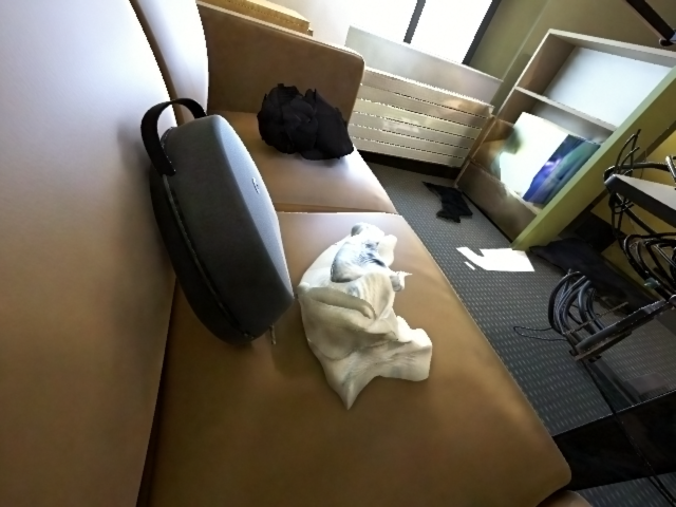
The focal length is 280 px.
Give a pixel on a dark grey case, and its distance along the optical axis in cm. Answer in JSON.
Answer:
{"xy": [229, 200], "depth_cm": 26.0}

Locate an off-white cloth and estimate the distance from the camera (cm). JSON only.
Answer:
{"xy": [386, 342], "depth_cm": 33.1}

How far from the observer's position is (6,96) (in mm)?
131

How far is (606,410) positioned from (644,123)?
4.227 feet

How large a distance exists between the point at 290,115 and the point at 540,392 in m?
1.233

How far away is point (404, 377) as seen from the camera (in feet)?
1.223

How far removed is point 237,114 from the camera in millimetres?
961

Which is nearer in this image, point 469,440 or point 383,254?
point 469,440

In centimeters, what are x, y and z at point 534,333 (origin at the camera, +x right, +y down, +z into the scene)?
(88.1, 35.7, 123.9)

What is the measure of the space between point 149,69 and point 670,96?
76.92 inches

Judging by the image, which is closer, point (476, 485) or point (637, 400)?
point (476, 485)

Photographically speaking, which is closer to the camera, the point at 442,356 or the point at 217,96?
the point at 442,356

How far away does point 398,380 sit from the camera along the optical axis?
14.56 inches

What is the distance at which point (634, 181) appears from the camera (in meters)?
0.409

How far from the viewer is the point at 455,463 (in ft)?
1.073

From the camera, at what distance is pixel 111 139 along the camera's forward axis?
21.2 cm

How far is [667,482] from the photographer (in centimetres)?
90.1

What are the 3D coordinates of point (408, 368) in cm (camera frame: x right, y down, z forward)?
(9.5, 15.5, 37.4)

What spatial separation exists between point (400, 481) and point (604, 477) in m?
0.425
